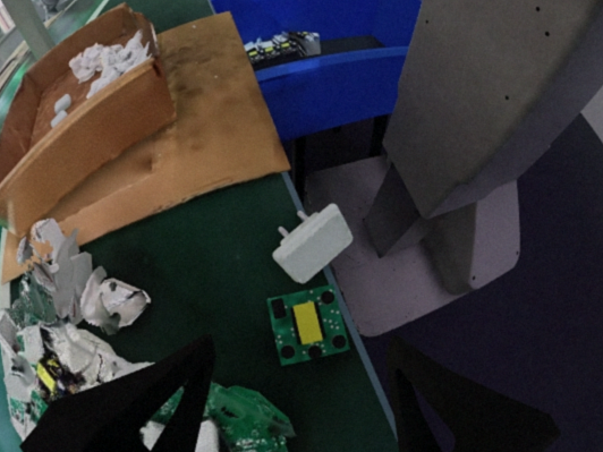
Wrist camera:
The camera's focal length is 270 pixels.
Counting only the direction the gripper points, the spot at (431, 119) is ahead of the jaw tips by 24.5 cm.
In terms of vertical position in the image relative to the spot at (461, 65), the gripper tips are further down.
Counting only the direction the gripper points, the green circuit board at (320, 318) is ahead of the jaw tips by 4.5 cm.
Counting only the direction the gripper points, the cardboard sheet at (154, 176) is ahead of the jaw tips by 12.9 cm.
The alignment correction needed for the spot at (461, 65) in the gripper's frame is 16.0 cm right and 17.3 cm up.
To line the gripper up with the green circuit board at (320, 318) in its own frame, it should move 1.0 cm right and 1.9 cm down.
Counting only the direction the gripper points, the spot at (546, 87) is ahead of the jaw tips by 8.0 cm.
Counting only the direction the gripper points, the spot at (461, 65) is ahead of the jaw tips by 17.2 cm.
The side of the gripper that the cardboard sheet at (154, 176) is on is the left.
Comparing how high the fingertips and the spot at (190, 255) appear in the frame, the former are lower.
